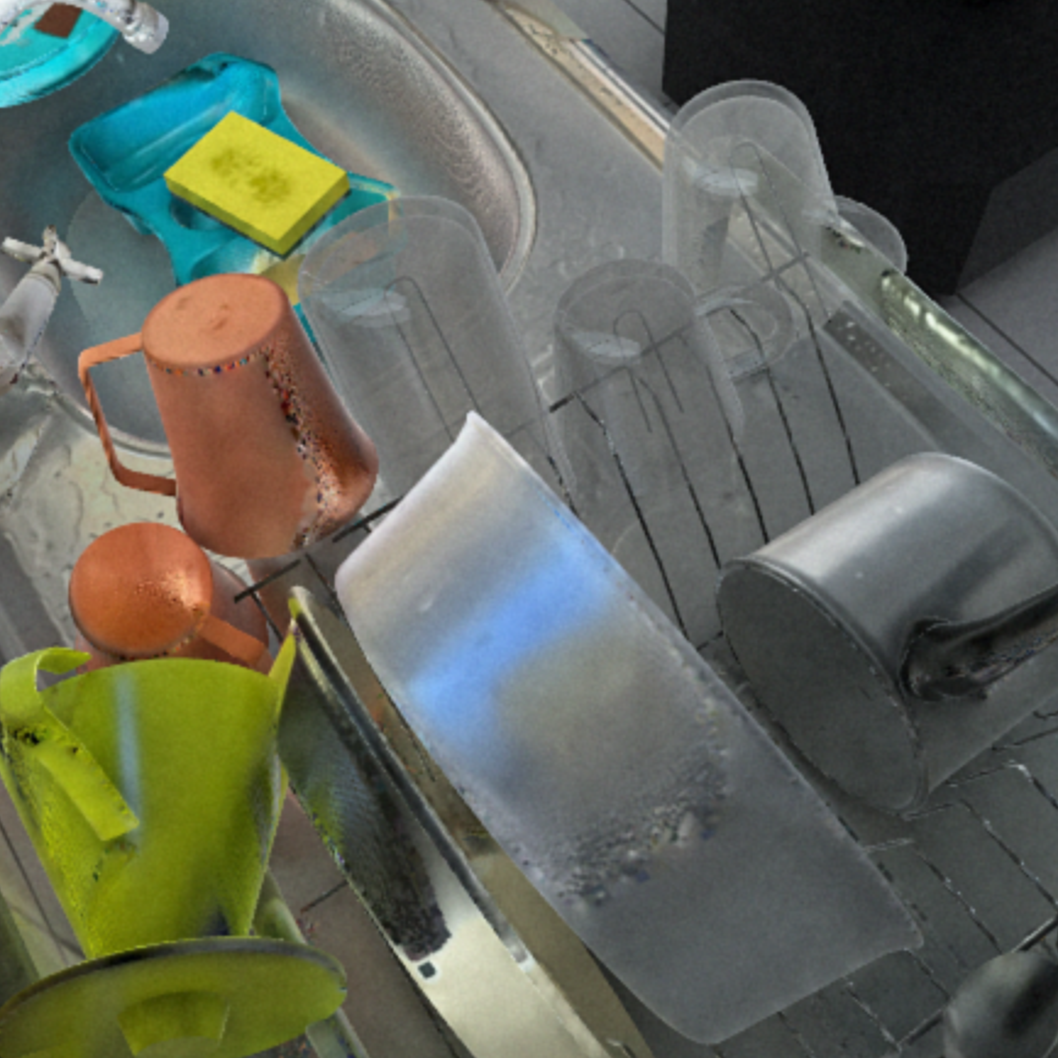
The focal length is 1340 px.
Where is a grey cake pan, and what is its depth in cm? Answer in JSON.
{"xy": [541, 624], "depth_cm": 37.7}
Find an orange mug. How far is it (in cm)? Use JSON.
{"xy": [240, 445], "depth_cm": 49.8}
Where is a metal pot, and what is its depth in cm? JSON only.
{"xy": [968, 590], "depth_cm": 53.0}
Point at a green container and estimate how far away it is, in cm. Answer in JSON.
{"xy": [157, 763], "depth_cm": 42.1}
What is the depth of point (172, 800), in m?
0.419
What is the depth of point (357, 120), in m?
1.009
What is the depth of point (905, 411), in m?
0.722
